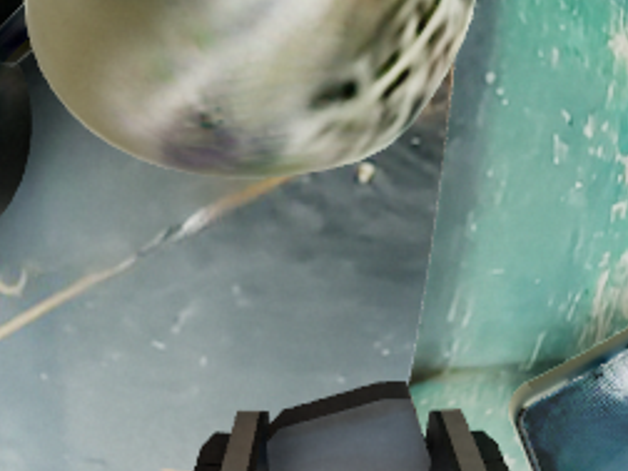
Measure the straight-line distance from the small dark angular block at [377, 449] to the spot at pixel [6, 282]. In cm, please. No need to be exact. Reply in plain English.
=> Straight line: 13 cm.
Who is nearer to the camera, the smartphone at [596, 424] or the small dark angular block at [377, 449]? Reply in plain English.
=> The small dark angular block is closest.
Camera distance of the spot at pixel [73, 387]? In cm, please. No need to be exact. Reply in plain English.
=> Roughly 14 cm.
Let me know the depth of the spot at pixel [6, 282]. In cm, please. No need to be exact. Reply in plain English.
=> Somewhere near 13 cm.
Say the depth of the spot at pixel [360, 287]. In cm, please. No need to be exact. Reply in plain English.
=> It's about 13 cm away.
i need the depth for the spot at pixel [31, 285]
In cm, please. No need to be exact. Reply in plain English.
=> About 13 cm.
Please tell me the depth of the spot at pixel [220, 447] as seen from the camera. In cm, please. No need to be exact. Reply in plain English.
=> Estimated at 9 cm.
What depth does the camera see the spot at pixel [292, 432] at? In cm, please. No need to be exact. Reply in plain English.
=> Roughly 9 cm.
